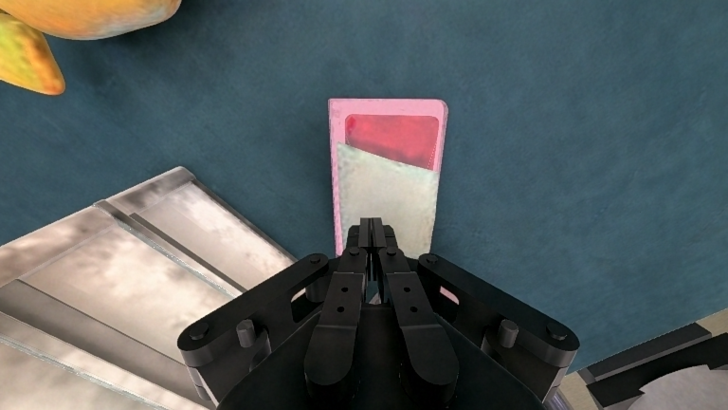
Prompt: What's the depth to the surface at (723, 87) (centimetres)?
Response: around 18 centimetres

Prompt: Range to the surface at (357, 270) (centimetres)?
Response: around 10 centimetres

Prompt: I'm checking: the surface at (475, 346) further than 11 centimetres from the camera? Write 1 for yes and 0 for no.
Response: 0

Prompt: I need to know: is the surface at (664, 254) over 52 centimetres from the camera? Write 1 for yes and 0 for no.
Response: 0

Prompt: Guess how far the surface at (671, 158) is from the lens. Give it in centimetres.
Response: around 20 centimetres

Prompt: what depth is the surface at (409, 25) at
Give it in centimetres.
Response: around 16 centimetres

Prompt: I'd like the distance from the camera to the surface at (144, 357). Give it in centimetres.
Response: around 10 centimetres

